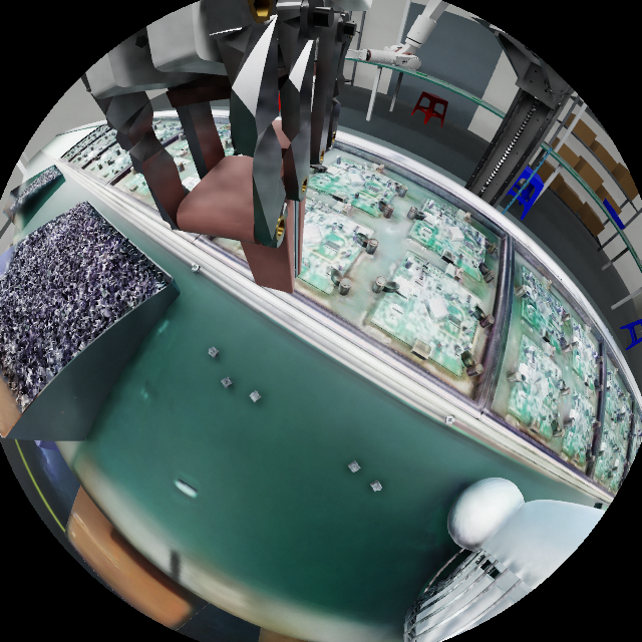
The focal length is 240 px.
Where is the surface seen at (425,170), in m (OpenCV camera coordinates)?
(0.167, -0.241, 0.298)

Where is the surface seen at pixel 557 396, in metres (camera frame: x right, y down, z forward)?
(0.298, 0.095, 0.179)

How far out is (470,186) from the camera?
0.662 metres

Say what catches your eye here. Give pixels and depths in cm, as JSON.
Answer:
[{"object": "green circuit board", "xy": [429, 331], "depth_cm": 19.8}, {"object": "circuit board tray", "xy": [345, 303], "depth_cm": 20.2}]

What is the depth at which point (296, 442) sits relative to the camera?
152 millimetres

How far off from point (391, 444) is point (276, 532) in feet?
0.365

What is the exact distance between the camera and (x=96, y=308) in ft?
0.445

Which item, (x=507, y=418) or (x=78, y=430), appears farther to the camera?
(x=507, y=418)

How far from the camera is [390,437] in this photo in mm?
158

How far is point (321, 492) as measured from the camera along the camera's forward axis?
0.139 metres

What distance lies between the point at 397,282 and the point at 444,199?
19.2cm

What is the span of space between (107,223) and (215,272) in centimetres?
20.4

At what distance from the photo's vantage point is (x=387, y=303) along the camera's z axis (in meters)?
0.205

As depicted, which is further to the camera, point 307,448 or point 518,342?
point 518,342

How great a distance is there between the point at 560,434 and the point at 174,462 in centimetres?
39.6

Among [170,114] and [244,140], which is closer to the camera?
[244,140]

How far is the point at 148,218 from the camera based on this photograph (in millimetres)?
219

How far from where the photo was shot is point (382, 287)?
0.652 ft
